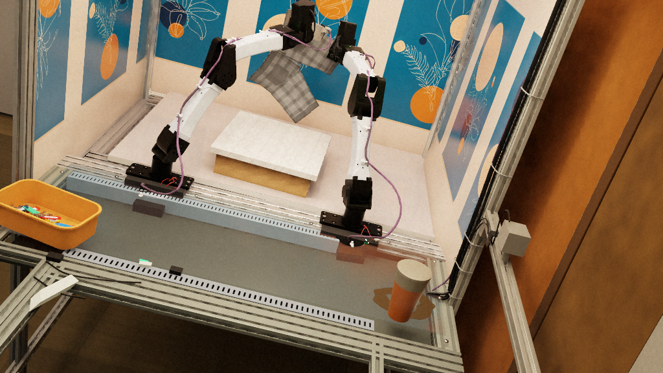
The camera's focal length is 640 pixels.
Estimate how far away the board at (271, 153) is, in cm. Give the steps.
Physical size: about 36.2 cm
Opposite edges: (216, 138), (321, 167)
Size in the image = sqrt((321 - 216)^2 + (167 - 138)^2) = 109 px
Depth = focal length * physical size / size in the image = 640 * 36.2 / 109 = 212.6 cm
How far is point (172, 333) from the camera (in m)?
2.528
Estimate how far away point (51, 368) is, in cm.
223.2
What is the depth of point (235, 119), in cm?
231.3
